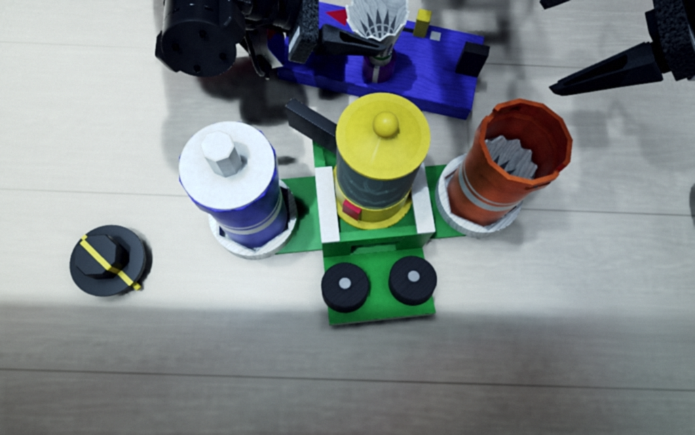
1. How far is the white stopper at (x=226, y=174) from me, looking through this camera?
roughly 15.2 inches
2. What's the distance from my viewpoint to pixel (x=100, y=110)?
roughly 23.0 inches
3. Quick one: depth of the yellow lidded container at (x=364, y=189)?
roughly 15.5 inches
4. Looking at this photo, what's the depth of the blue tube at (x=256, y=234)?
roughly 18.9 inches
5. How far back from the lens is pixel (x=377, y=425)?
roughly 19.4 inches
6. Along the viewing direction, how far away is the cap at (x=95, y=270)?
roughly 19.0 inches
7. Please estimate how far the orange tube at (x=480, y=187) lies from the blue tube at (x=256, y=234).
roughly 8.8 inches
